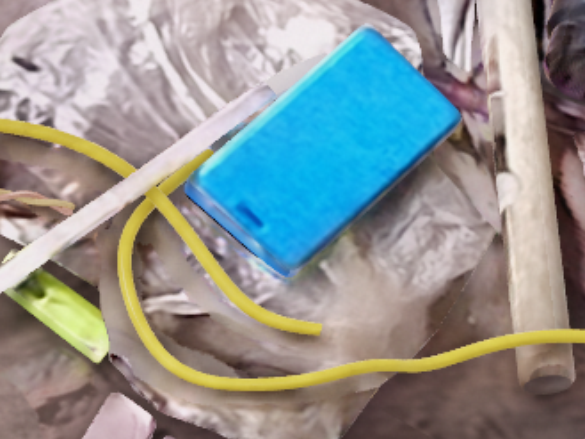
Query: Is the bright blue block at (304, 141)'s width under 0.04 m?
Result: nope
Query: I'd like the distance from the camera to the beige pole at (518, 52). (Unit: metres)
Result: Its depth is about 1.58 m.
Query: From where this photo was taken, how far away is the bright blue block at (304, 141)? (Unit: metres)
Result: 1.53 m.
